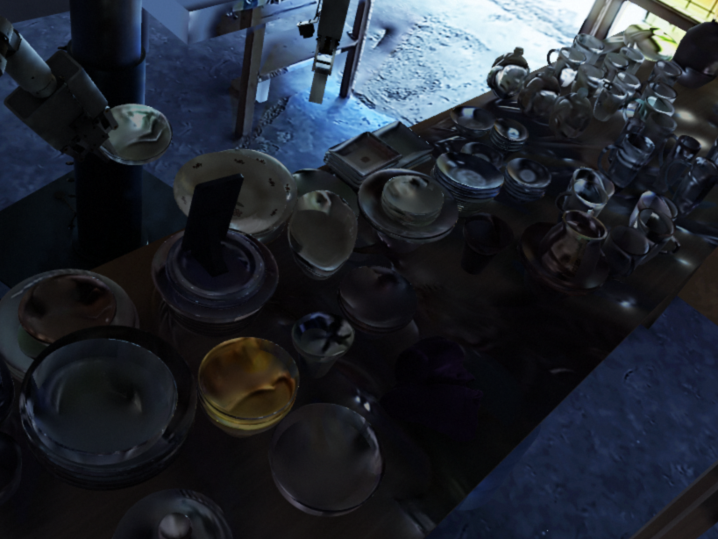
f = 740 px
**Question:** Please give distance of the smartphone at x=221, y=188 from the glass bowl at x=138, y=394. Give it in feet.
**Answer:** 1.0

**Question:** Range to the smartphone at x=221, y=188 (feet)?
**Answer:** 3.5

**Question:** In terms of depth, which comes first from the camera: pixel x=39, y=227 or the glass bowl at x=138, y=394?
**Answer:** glass bowl at x=138, y=394

